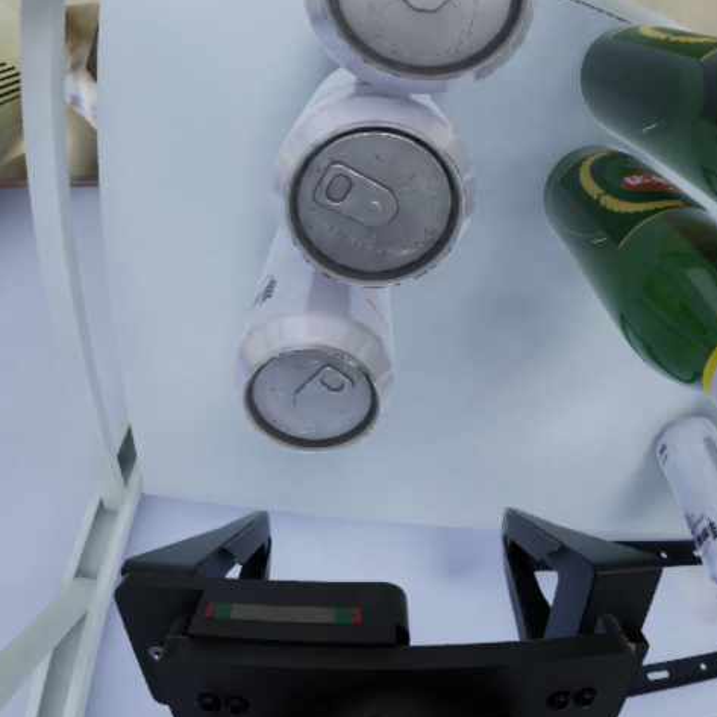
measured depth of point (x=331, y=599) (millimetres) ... 103
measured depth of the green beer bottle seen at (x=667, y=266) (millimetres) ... 179
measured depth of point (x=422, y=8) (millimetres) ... 118
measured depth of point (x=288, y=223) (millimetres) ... 155
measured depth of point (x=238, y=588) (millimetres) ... 106
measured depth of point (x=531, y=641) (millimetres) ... 90
